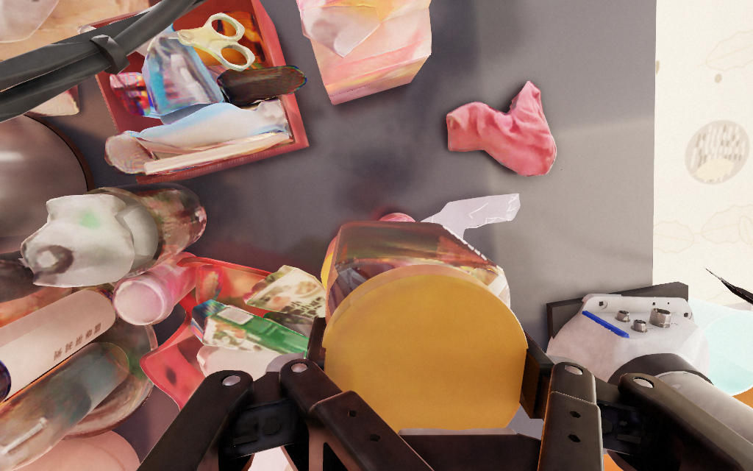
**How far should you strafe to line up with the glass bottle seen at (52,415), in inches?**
13.8 inches to the left.

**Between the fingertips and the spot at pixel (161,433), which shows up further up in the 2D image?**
The fingertips.

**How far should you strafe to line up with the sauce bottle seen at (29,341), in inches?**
14.0 inches to the left.

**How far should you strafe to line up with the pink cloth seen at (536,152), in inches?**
7.9 inches to the right.

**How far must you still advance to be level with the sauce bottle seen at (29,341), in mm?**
Around 201 millimeters.

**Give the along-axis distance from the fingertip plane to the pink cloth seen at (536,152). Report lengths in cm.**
Around 30.5 centimeters.

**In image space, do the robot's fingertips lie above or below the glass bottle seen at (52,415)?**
Above.

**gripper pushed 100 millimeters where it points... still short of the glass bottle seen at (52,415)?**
Yes.

